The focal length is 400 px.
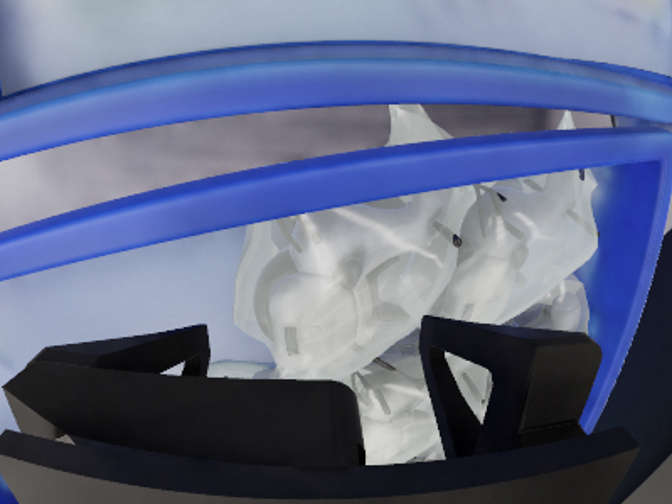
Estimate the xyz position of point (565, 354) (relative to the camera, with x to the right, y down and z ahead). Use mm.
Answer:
(49, 21, 74)

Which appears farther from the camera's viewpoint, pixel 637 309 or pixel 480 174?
pixel 637 309

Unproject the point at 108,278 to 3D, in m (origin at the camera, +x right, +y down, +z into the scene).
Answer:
(-0.135, 0.016, 0.214)

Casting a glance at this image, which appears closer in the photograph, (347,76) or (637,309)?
(347,76)

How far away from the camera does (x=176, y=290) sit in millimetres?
229

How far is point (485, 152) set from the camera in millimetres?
148

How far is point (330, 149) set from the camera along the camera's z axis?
0.223m

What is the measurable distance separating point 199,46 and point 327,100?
97 mm

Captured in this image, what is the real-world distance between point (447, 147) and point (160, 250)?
163 mm

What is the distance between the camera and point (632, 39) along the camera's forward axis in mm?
228

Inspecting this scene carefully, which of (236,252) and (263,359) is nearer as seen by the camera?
(236,252)

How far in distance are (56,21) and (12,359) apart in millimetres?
228

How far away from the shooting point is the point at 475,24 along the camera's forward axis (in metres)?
0.203

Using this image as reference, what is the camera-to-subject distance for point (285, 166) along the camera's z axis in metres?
0.142

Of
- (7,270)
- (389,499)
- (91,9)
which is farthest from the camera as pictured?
(91,9)

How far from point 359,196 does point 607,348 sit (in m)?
0.240

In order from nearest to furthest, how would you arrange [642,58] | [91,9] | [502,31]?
[91,9] < [502,31] < [642,58]

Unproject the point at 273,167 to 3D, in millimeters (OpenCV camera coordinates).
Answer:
(-22, -30, 142)

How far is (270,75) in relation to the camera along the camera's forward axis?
0.119 metres

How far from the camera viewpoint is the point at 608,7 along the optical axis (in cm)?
21.4

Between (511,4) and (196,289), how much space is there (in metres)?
0.262

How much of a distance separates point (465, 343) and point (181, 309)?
7.23 inches

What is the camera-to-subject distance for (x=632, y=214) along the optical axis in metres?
0.211
